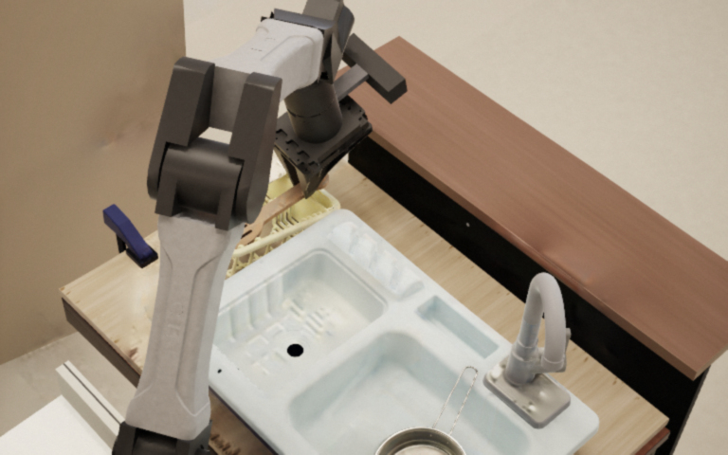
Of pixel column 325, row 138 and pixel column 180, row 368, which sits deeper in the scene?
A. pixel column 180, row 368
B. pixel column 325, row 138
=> B
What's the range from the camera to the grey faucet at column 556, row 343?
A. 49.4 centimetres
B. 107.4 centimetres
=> B
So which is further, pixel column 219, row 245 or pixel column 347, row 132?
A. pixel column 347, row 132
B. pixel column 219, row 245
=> A
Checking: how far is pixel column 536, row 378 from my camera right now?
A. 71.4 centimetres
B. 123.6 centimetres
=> B
